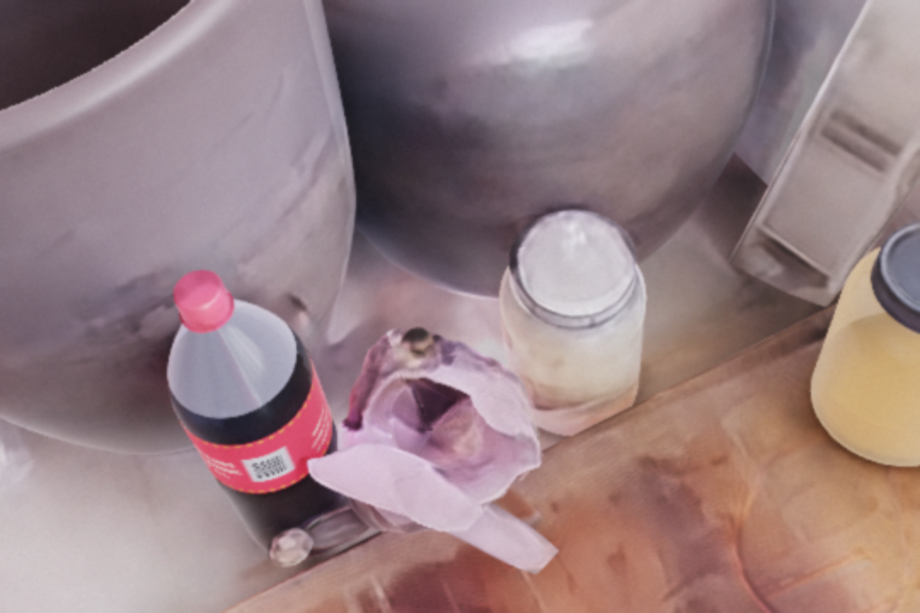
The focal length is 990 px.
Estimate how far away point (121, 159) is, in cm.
59.0
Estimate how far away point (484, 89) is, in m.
0.732
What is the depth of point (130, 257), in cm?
64.8
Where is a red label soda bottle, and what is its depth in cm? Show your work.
Position in the image: (270, 429)
Edges: (199, 452), (320, 383)
Apparent size = √((320 − 199)² + (452 − 383)²) = 139 px
Physical size ≈ 10.0 cm
Depth = focal length × physical size ÷ apparent size = 990 × 10.0 ÷ 139 = 71.2 cm
